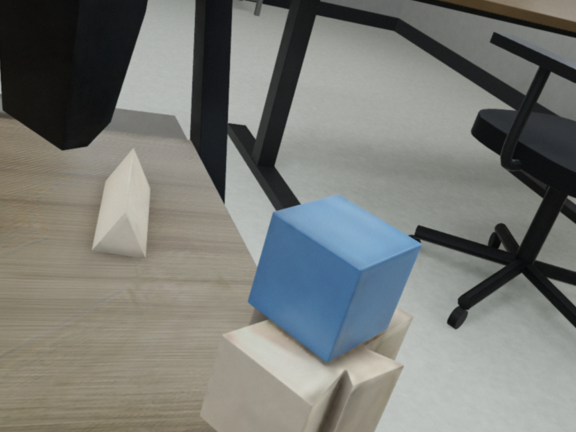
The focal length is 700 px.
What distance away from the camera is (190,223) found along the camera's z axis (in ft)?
1.296

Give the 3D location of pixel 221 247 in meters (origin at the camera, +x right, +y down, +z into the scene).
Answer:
(-0.037, 0.017, 0.380)

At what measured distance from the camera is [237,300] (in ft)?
1.112

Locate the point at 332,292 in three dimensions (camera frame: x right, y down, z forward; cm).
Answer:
(1.1, 1.9, 17.6)

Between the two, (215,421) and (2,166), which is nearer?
(215,421)

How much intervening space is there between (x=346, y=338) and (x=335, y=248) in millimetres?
26

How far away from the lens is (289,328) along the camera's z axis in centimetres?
18.8

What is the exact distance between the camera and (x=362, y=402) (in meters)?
0.187

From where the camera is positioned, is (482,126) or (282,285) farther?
(482,126)

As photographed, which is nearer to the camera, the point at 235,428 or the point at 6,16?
the point at 6,16

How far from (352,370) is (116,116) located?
37.9 centimetres

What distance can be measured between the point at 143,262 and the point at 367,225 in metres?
0.183

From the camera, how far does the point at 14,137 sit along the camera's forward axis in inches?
17.06

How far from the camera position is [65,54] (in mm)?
138

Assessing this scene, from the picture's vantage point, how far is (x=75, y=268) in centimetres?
32.7

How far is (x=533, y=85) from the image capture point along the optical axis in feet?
5.173

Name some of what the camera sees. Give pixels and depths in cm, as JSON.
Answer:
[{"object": "cream triangular block", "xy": [128, 208], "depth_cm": 34.6}, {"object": "blue cube", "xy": [324, 278], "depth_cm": 17.7}]

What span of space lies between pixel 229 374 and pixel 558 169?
156.6cm
